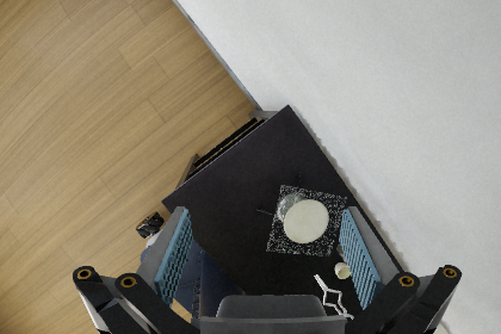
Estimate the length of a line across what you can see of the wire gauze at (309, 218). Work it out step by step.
Physical size ≈ 10.8 cm
Opposite edges: (281, 230), (327, 211)
Apparent size = sqrt((327 - 281)^2 + (230 - 211)^2) = 50 px
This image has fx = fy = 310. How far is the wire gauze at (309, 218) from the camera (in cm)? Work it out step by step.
Distance from the camera = focal length * physical size / apparent size = 310 * 10.8 / 50 = 67.0 cm
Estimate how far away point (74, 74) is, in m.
1.36
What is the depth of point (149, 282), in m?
0.11
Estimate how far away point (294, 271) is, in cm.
79.3
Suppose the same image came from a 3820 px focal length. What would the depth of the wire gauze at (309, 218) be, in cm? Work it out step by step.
Distance from the camera = focal length * physical size / apparent size = 3820 * 10.8 / 50 = 825.1 cm
